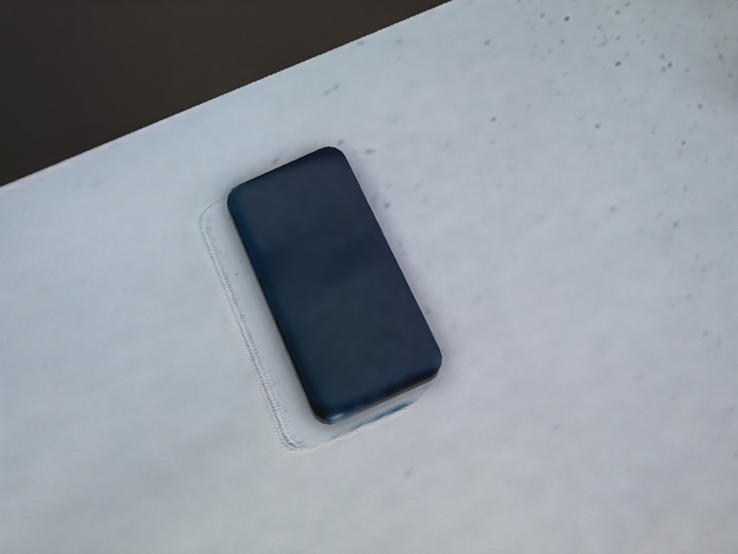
Please tell me the depth of point x=332, y=159 as seen from the camera. (in inches) Number only.
41.1

Point x=321, y=193 — depth, in inches? Number only.
40.7

Given 20 in, is point x=390, y=276 nearer the camera than that? (yes/no)
No

How far from point x=353, y=388 is point x=418, y=358, in inches? Number only.
1.8

